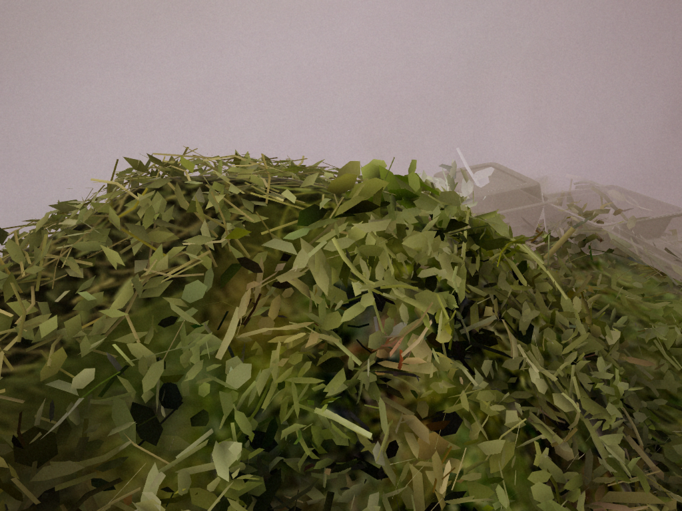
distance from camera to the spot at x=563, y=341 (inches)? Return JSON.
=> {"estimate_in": 10.9}
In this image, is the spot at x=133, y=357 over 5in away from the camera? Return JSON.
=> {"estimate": true}
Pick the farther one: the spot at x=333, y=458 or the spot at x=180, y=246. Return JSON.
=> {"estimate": "spot at x=180, y=246"}
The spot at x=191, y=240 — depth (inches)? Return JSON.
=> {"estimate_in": 10.6}
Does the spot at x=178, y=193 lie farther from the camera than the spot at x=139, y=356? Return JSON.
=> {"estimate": true}
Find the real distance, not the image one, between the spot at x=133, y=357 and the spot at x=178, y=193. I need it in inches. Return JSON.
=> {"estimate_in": 3.6}
